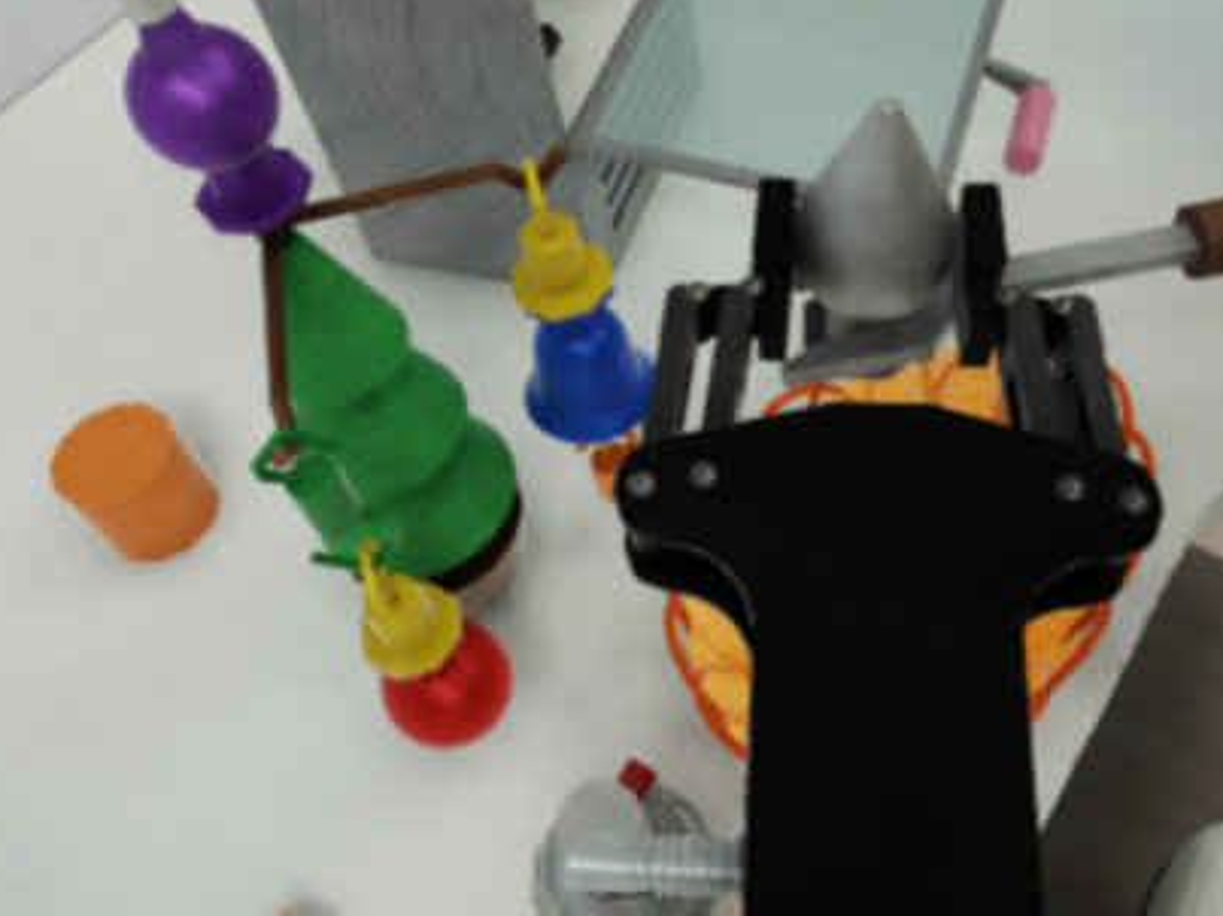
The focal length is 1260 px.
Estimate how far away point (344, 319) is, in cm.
32.5
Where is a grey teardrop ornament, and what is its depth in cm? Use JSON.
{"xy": [860, 195], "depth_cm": 22.9}
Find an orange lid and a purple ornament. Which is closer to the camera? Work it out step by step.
Orange lid: at (138, 511), depth ≈ 43.1 cm
Purple ornament: at (213, 80), depth ≈ 26.2 cm
Compare the depths: 26.2 < 43.1
Closer to the camera: purple ornament
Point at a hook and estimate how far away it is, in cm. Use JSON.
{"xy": [326, 486], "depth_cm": 28.4}
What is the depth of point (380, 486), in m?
0.358
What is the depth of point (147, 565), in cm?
45.5
